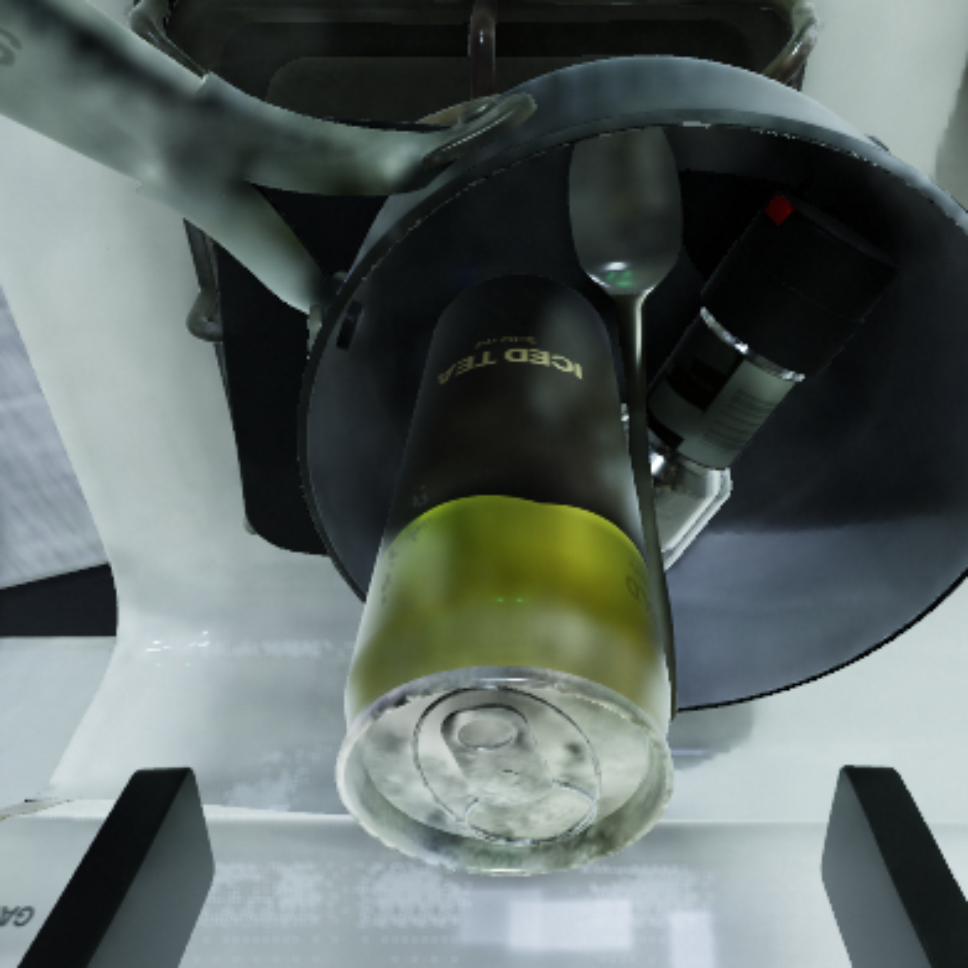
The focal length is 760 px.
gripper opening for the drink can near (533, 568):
5.0 cm.
